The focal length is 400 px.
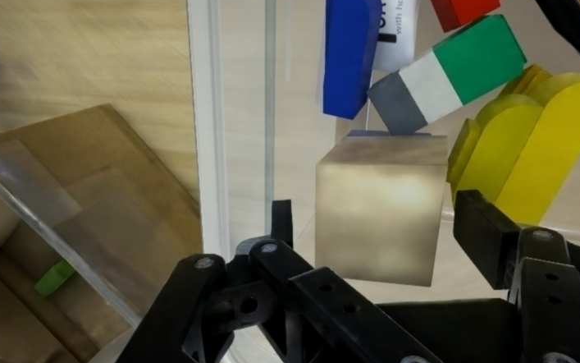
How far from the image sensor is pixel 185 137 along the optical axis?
1.003 ft

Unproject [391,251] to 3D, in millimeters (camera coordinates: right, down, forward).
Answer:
(43, 30, 169)

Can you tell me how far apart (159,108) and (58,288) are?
9.61 inches

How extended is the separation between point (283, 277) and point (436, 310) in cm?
3.7

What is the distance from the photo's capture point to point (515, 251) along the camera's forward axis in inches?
4.71

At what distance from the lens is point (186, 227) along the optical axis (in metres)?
0.298

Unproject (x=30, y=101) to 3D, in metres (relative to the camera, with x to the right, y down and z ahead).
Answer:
(-0.221, -0.068, 0.342)

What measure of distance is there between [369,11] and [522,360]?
0.165 metres

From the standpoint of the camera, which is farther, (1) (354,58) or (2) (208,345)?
(1) (354,58)

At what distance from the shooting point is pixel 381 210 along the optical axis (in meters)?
0.164

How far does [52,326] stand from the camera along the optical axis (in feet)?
1.344

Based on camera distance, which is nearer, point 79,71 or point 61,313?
point 79,71

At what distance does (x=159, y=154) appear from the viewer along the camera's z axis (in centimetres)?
31.9

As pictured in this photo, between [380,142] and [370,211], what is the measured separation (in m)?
0.042

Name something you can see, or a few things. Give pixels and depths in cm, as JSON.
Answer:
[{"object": "long blue block", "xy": [349, 20], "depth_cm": 19.6}, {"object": "green white grey block", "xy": [476, 73], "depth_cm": 19.7}, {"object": "cube", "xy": [381, 241], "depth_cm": 16.9}]

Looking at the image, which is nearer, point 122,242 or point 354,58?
point 354,58

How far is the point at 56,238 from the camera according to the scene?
223 millimetres

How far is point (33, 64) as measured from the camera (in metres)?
0.327
